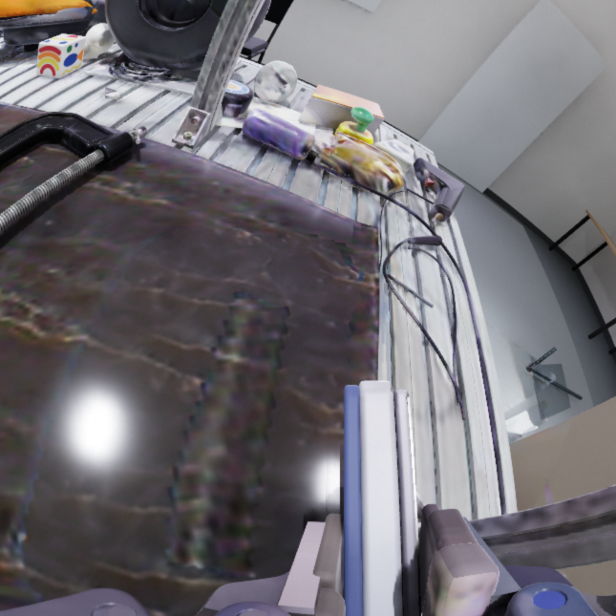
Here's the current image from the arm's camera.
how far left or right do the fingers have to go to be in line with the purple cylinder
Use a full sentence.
I need to move sideways to line up with the purple cylinder, and the move is 88 mm to the left.

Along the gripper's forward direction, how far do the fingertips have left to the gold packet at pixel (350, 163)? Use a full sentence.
The approach-axis offset between the TCP and the gold packet is 282 mm.

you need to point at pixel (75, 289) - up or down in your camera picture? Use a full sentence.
Seen from the hand camera, aiming at pixel (75, 289) calls for a shift up.

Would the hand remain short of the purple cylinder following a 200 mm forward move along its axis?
Yes

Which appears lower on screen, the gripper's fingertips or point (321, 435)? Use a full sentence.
In the picture, the gripper's fingertips appear lower than point (321, 435).

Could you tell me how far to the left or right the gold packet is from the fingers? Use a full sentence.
The sideways correction needed to align the end effector with the gold packet is 17 mm to the left.

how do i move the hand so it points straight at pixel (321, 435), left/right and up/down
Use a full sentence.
To point right at pixel (321, 435), I need to shift 31 mm to the left and 4 mm up.

